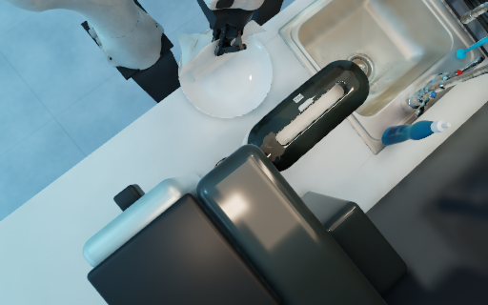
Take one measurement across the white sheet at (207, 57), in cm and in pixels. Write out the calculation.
Physical size ≈ 10.4 cm
Opposite edges: (207, 33), (208, 74)
Size in the image = sqrt((208 - 207)^2 + (74 - 33)^2) = 41 px
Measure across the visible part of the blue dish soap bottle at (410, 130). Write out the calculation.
Physical size ≈ 13.7 cm
Opposite edges: (381, 137), (430, 127)
Size in the image = sqrt((430 - 381)^2 + (137 - 127)^2) = 50 px
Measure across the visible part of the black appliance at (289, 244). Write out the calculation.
Physical size ≈ 12.1 cm
Opposite edges: (257, 271), (319, 221)
Size in the image = sqrt((319 - 257)^2 + (271 - 221)^2) = 80 px
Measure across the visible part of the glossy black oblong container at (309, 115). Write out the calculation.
Physical size ≈ 11.5 cm
Opposite edges: (290, 94), (326, 135)
Size in the image = sqrt((326 - 290)^2 + (135 - 94)^2) = 55 px
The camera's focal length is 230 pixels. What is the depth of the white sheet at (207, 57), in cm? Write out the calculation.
Distance = focal length * physical size / size in the image = 230 * 10.4 / 41 = 58.3 cm
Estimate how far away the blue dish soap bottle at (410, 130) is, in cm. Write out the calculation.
Distance = focal length * physical size / size in the image = 230 * 13.7 / 50 = 63.0 cm
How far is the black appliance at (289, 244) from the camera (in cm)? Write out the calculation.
Distance = focal length * physical size / size in the image = 230 * 12.1 / 80 = 34.8 cm
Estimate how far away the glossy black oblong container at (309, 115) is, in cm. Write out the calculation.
Distance = focal length * physical size / size in the image = 230 * 11.5 / 55 = 48.1 cm
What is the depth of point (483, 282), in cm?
33.2
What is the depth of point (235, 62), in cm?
66.0
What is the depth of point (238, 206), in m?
0.34
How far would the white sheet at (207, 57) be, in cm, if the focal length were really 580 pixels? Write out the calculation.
Distance = focal length * physical size / size in the image = 580 * 10.4 / 41 = 147.1 cm
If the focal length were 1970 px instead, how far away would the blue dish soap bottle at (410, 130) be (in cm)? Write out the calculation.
Distance = focal length * physical size / size in the image = 1970 * 13.7 / 50 = 539.8 cm
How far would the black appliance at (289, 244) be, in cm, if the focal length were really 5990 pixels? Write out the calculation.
Distance = focal length * physical size / size in the image = 5990 * 12.1 / 80 = 906.0 cm
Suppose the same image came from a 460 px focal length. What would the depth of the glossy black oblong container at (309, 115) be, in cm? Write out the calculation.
Distance = focal length * physical size / size in the image = 460 * 11.5 / 55 = 96.2 cm
